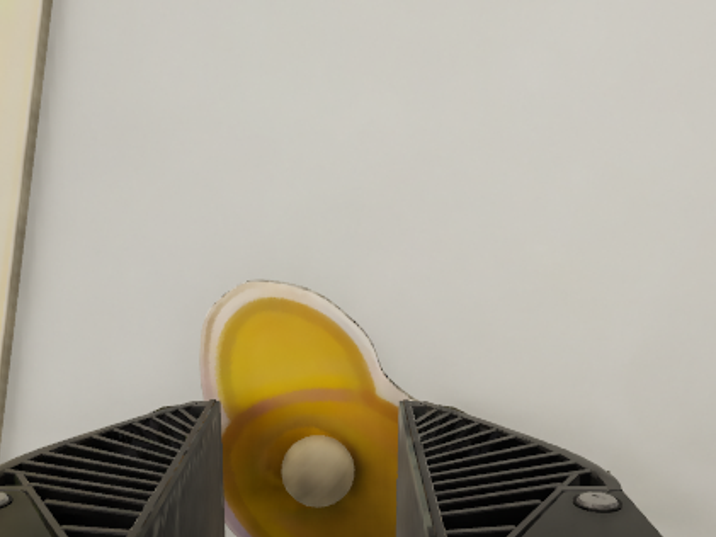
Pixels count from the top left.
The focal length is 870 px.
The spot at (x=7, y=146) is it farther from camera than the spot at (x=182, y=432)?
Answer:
yes
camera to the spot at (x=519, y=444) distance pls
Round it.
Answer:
12 cm
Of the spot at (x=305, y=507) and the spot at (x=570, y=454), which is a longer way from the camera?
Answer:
the spot at (x=305, y=507)
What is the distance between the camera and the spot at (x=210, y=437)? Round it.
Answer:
13 cm
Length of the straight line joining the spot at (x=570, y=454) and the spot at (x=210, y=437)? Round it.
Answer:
5 cm
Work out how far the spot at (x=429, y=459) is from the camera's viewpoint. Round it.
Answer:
11 cm
